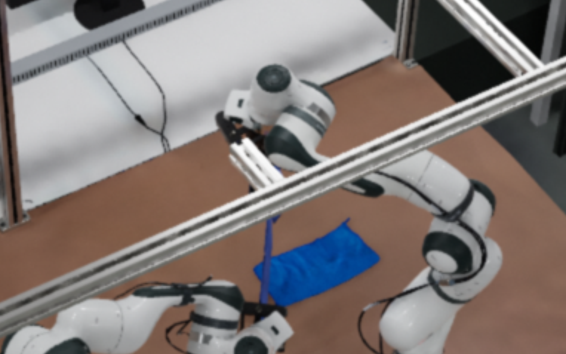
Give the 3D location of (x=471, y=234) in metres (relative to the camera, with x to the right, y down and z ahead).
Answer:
(0.385, 0.118, 4.043)

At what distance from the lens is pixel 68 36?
547.9 centimetres

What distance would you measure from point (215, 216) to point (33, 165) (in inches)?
69.80

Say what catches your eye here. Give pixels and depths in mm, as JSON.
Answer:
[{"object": "blue towel", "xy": [348, 249], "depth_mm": 4948}, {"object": "blue folded fabric", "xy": [265, 259], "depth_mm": 4400}]

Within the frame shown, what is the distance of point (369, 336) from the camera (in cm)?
476.4

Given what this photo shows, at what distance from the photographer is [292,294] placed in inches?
190.58

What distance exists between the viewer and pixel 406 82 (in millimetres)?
5385

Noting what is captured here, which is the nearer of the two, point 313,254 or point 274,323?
point 274,323

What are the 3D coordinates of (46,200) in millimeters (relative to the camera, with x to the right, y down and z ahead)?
(-600, 60, 5048)

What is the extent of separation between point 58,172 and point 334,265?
770mm

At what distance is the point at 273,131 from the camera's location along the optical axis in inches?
157.12

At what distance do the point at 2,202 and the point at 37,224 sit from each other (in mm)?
113

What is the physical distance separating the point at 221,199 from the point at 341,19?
2.564ft

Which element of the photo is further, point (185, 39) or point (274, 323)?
point (185, 39)

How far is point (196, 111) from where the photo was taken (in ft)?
17.362

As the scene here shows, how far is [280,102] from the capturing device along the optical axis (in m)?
4.007

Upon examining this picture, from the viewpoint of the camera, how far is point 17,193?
4.881 metres
